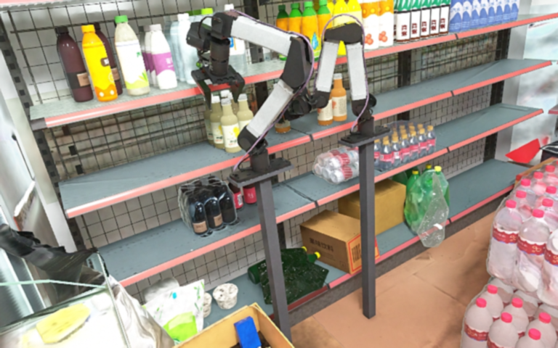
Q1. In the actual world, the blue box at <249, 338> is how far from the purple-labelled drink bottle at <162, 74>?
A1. 3 ft

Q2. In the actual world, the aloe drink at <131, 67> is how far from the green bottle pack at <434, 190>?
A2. 5 ft

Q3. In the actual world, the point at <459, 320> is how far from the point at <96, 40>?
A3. 6 ft

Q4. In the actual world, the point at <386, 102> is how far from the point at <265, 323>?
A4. 4 ft

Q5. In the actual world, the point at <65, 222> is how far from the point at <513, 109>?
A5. 9 ft

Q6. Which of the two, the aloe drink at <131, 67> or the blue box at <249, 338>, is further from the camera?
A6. The blue box

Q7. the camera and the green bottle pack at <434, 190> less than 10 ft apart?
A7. Yes

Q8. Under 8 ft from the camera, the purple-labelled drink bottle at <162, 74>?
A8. Yes

